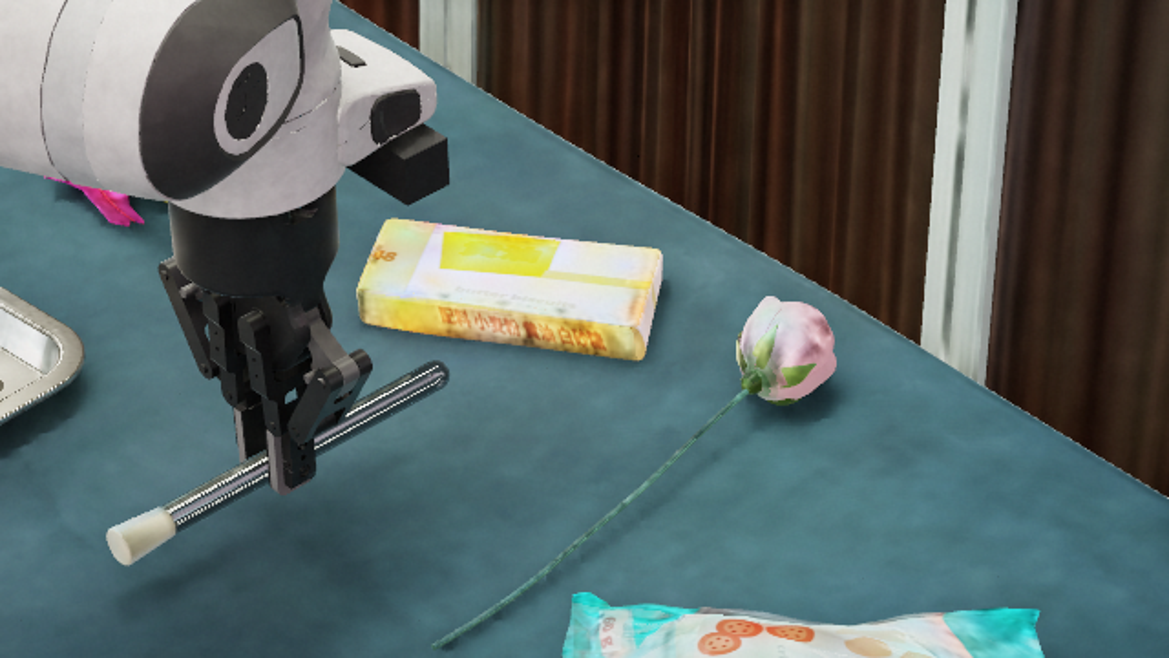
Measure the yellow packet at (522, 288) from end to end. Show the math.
Physical size ~ 15.1 cm
Edges: (363, 268), (655, 306)
Size in the image = sqrt((655 - 363)**2 + (306 - 268)**2) = 294 px
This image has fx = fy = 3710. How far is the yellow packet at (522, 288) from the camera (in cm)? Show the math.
Distance from the camera = focal length * physical size / size in the image = 3710 * 15.1 / 294 = 190.5 cm
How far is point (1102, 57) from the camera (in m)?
1.838
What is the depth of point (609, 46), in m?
2.194
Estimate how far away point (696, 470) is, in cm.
179.3
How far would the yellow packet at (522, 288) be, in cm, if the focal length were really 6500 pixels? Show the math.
Distance from the camera = focal length * physical size / size in the image = 6500 * 15.1 / 294 = 333.8 cm
